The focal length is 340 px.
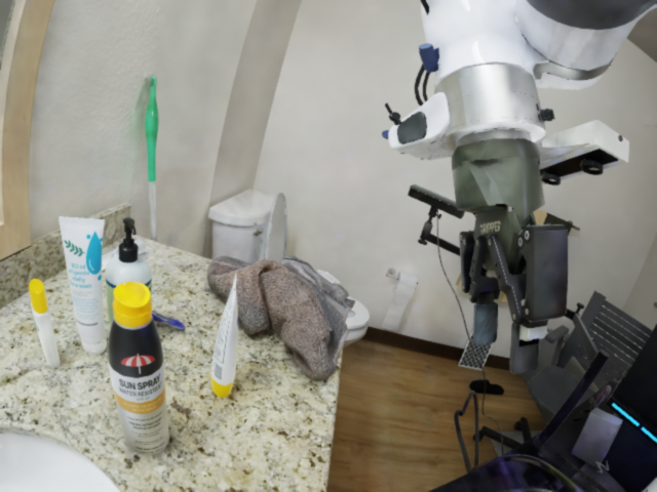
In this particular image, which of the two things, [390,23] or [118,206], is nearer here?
[118,206]

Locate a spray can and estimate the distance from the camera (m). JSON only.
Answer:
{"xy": [130, 343], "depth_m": 0.222}

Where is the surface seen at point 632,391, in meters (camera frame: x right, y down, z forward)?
(0.665, 0.317, 0.467)

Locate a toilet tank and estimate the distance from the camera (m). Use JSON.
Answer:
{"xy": [237, 210], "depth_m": 1.220}

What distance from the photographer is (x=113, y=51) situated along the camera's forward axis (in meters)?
0.474

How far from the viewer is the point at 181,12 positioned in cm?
61.9

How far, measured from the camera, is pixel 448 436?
4.577ft

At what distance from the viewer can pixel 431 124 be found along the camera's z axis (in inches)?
9.50

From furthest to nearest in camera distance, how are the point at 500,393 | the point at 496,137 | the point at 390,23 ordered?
1. the point at 500,393
2. the point at 390,23
3. the point at 496,137

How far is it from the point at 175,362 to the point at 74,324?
0.588 feet

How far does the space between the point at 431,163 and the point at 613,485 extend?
159.4 centimetres

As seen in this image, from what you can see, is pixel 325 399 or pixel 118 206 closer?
pixel 325 399

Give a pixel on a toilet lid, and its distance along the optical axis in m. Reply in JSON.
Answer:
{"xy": [274, 251], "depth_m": 1.451}

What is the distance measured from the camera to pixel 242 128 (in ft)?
4.436

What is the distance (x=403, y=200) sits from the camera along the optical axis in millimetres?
1754

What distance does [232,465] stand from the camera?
0.297 metres

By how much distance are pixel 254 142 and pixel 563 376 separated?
1.883 meters

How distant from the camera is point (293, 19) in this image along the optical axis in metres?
1.449

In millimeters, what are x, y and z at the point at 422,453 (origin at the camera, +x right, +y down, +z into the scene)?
(423, 937, 1271)

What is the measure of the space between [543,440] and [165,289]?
825 mm

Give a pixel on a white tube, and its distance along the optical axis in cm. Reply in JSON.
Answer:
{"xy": [227, 327], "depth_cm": 34.0}

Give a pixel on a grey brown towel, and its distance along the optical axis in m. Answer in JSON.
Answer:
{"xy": [291, 314], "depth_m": 0.480}
